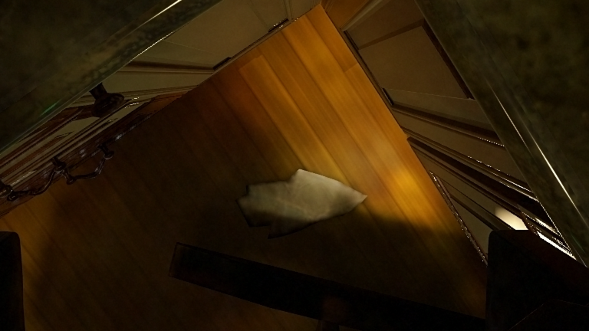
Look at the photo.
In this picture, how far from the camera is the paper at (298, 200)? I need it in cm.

132.5 cm.

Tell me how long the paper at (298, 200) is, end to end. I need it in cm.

22.0 cm.

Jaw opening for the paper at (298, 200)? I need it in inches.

4.5 in.

